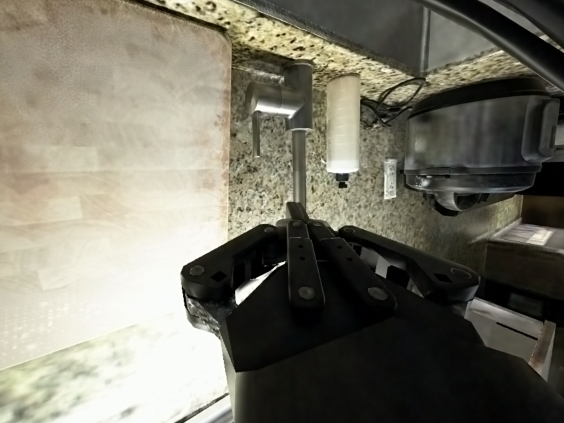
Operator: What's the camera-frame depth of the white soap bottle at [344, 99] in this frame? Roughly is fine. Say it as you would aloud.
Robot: Fifteen inches.
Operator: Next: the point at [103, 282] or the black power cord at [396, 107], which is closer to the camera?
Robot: The point at [103, 282].
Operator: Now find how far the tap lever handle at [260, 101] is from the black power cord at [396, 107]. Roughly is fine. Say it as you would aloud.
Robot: Eighteen inches.
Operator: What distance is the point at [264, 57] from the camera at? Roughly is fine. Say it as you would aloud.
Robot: Eleven inches.
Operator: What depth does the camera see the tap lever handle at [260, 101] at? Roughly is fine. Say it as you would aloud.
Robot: Eleven inches.
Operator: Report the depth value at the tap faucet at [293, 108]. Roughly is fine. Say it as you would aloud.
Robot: Twelve inches.
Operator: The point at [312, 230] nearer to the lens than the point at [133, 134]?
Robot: Yes.
